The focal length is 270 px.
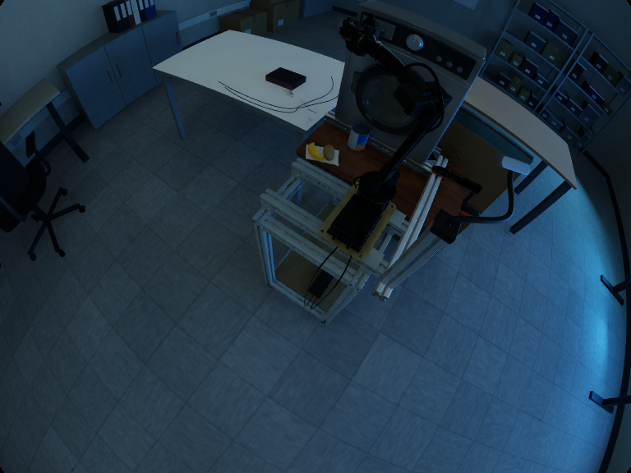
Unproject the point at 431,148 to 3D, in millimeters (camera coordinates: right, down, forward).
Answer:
(388, -295, 809)

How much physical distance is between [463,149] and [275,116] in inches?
31.21

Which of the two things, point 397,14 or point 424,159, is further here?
point 424,159

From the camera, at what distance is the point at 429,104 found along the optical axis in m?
0.385

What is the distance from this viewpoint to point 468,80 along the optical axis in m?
0.574

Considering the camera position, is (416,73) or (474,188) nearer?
(416,73)

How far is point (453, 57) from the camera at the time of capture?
21.56 inches

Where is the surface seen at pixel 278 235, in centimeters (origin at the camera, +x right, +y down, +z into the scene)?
(-10.7, -0.4, 76.7)

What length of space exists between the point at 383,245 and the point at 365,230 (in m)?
0.169

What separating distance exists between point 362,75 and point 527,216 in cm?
172.8

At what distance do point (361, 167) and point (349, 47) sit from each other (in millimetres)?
457

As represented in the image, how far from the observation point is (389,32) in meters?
0.588

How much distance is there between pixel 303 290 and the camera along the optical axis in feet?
4.248

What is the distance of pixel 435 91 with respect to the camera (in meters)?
0.398

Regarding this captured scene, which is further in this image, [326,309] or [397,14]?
[326,309]

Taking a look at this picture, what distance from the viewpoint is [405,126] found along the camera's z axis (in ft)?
2.577

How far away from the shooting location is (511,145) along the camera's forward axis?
84.8 centimetres
